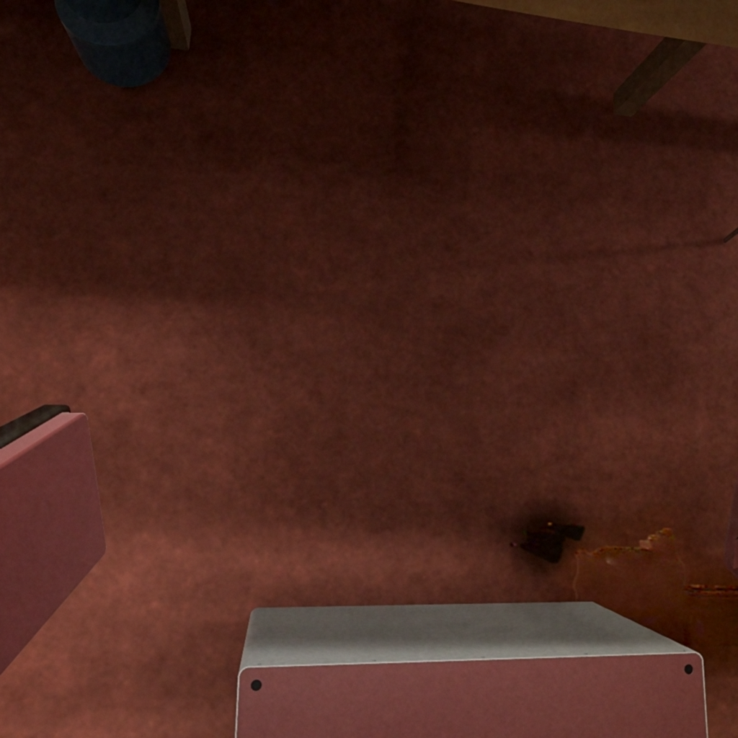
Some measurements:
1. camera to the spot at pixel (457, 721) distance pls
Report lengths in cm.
67.9cm
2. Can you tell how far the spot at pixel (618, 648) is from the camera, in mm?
741mm
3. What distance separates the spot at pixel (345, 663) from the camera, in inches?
26.4in
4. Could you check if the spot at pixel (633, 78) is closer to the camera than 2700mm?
yes
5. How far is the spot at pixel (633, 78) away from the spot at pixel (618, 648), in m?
1.005m
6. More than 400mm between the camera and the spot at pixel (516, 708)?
yes
